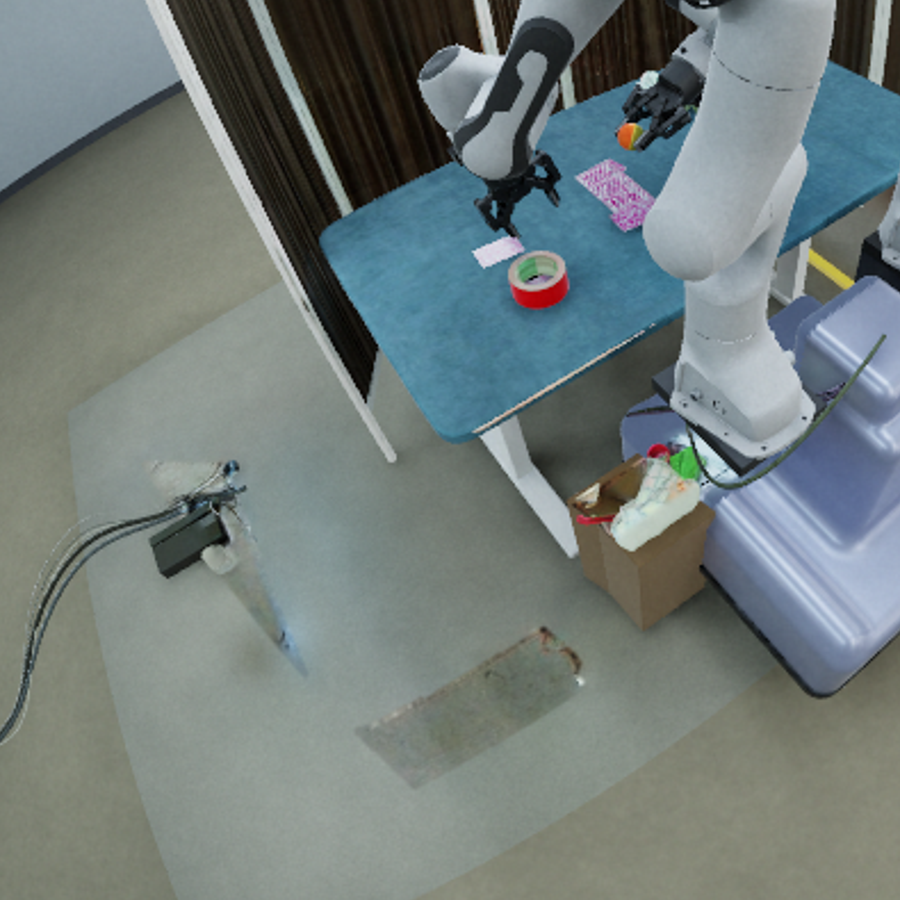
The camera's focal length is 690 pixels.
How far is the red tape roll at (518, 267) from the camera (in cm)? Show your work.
Real span ~ 9.8 cm
Edge pixels: (510, 286), (566, 272)
Span in pixels = sqrt((566 - 510)**2 + (286 - 272)**2) = 58 px
Depth = focal length * real span / span in pixels = 690 * 9.8 / 58 = 116.6 cm
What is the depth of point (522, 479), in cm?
178.9
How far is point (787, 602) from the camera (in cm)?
113.1
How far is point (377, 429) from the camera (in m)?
1.815
